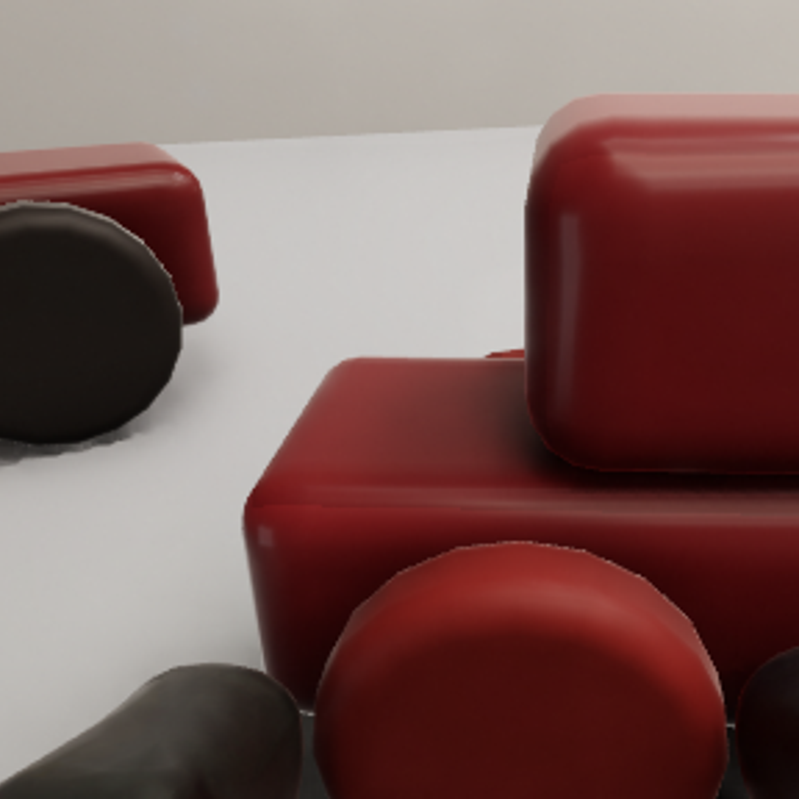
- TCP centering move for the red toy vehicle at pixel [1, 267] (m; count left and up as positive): 0.089, 0.029
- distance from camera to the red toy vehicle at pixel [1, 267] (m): 0.151
